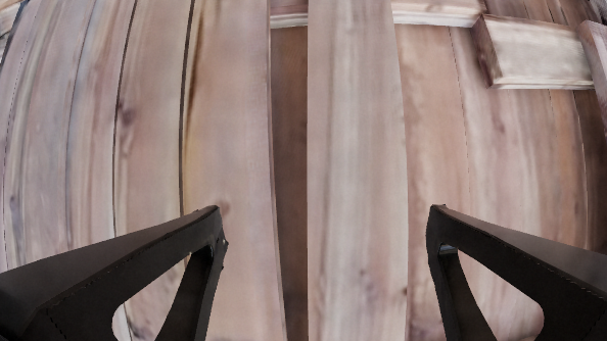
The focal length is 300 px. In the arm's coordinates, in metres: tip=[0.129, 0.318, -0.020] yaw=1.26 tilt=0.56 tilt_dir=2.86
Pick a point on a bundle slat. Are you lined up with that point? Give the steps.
Bundle slat: at (352, 197)
Where the gripper would land: (325, 216)
Offset right in the image ≈ 0.016 m
Offset up in the image ≈ 0.010 m
Image right, in the arm's axes = (cos(yaw), sin(yaw)) = (cos(1.26), sin(1.26)) = (0.306, 0.952)
Image up, in the arm's axes = (-sin(yaw), cos(yaw)) = (-0.952, 0.306)
Move = offset right × image right + offset up × image up = 0.016 × (0.306, 0.952) + 0.010 × (-0.952, 0.306) = (-0.005, 0.018) m
New position = tip + move = (0.129, 0.318) + (-0.005, 0.018) = (0.124, 0.336) m
Distance to move = √((-0.005)² + 0.018²) = 0.019 m
Lined up (within 0.02 m)? 0.019 < 0.02, so yes
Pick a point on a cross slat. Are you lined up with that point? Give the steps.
Cross slat: at (512, 44)
Where the gripper would land: (325, 216)
Offset right in the image ≈ 0.158 m
Offset up in the image ≈ 0.132 m
Image right, in the arm's axes = (cos(yaw), sin(yaw)) = (cos(1.26), sin(1.26)) = (0.306, 0.952)
Image up, in the arm's axes = (-sin(yaw), cos(yaw)) = (-0.952, 0.306)
Move = offset right × image right + offset up × image up = 0.158 × (0.306, 0.952) + 0.132 × (-0.952, 0.306) = (-0.077, 0.191) m
New position = tip + move = (0.129, 0.318) + (-0.077, 0.191) = (0.052, 0.509) m
Distance to move = √((-0.077)² + 0.191²) = 0.206 m
Lined up (within 0.02 m)? 0.206 ≥ 0.02, so no
